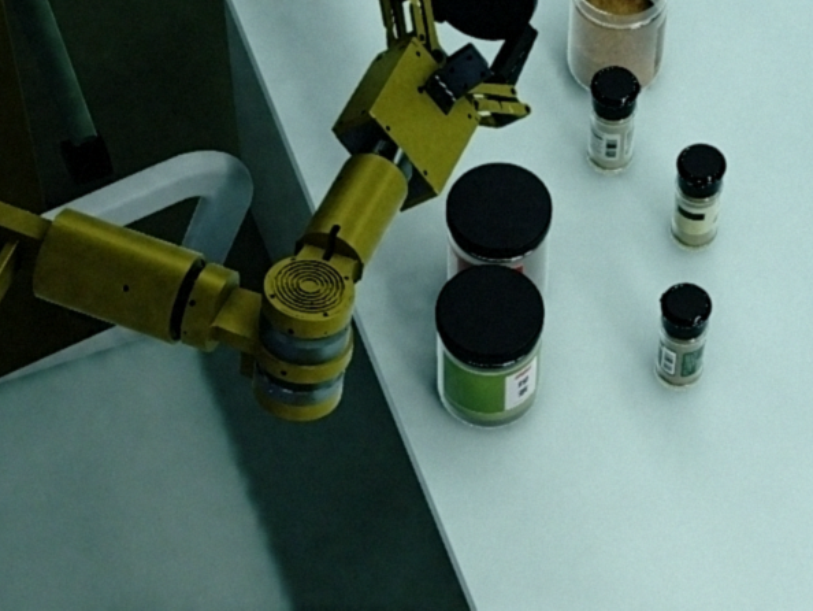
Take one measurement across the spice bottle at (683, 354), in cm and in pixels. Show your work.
Physical span ≈ 3.8 cm
Edge pixels: (656, 351), (703, 357)
Span in the image = √((703 − 656)² + (357 − 351)²) = 47 px
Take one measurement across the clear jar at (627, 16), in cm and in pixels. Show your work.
Physical span ≈ 8.2 cm
Edge pixels: (569, 13), (666, 18)
Span in the image = √((666 − 569)² + (18 − 13)²) = 97 px
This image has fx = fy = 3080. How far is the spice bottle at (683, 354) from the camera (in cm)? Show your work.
Distance = focal length × physical span ÷ span in the image = 3080 × 3.8 ÷ 47 = 249.0 cm
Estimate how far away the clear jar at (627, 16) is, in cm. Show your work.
Distance = focal length × physical span ÷ span in the image = 3080 × 8.2 ÷ 97 = 260.4 cm
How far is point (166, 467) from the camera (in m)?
2.77
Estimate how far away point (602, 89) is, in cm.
254.4
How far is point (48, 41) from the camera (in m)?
3.46
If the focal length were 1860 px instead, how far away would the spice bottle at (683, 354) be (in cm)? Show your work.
Distance = focal length × physical span ÷ span in the image = 1860 × 3.8 ÷ 47 = 150.4 cm
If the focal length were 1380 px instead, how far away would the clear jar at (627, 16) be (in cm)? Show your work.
Distance = focal length × physical span ÷ span in the image = 1380 × 8.2 ÷ 97 = 116.7 cm
